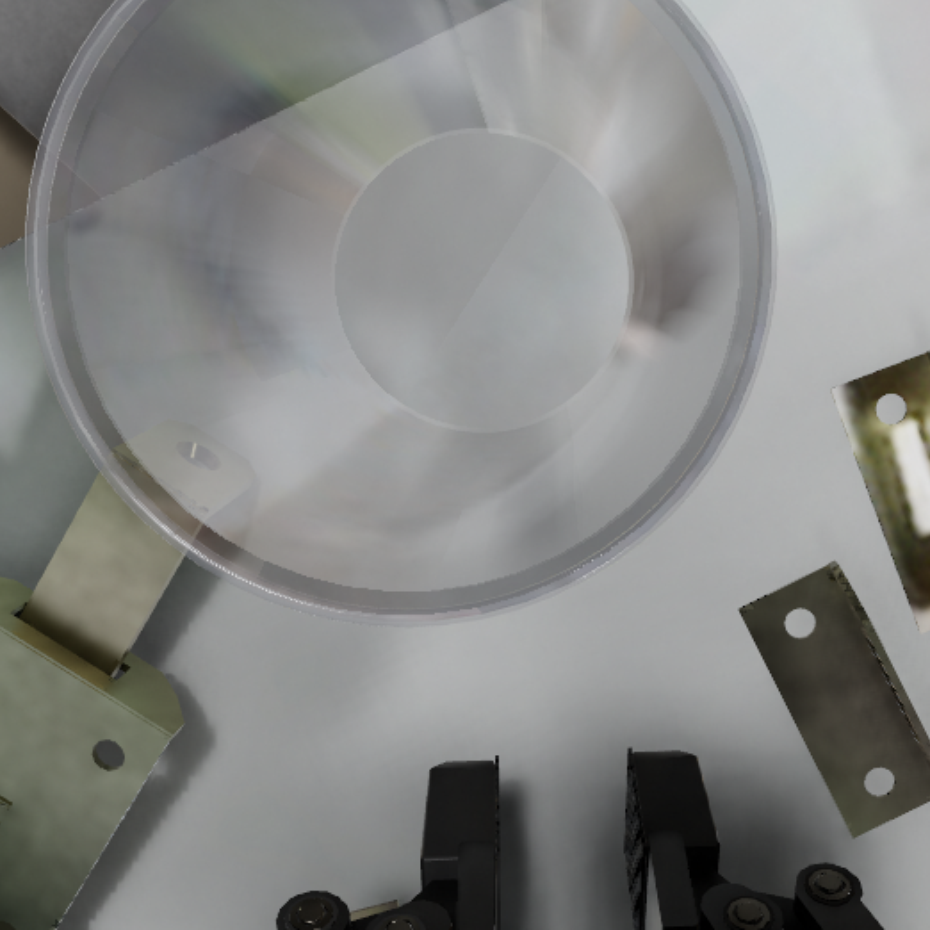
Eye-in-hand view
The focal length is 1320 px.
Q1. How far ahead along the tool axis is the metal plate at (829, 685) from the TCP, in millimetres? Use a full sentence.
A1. The metal plate at (829, 685) lies ahead of the gripper tips, along the gripper axis, by 26 millimetres.

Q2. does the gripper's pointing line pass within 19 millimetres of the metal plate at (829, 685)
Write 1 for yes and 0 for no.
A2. 0

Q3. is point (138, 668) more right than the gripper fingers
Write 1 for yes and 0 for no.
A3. 0

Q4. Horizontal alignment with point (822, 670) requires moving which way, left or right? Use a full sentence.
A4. With the gripper as reference, point (822, 670) sits to the right.

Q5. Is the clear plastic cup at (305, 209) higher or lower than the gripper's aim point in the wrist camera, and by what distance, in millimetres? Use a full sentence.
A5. On the wrist cam picture, the clear plastic cup is away from where the fingers aim, vertically, by 66 millimetres up.

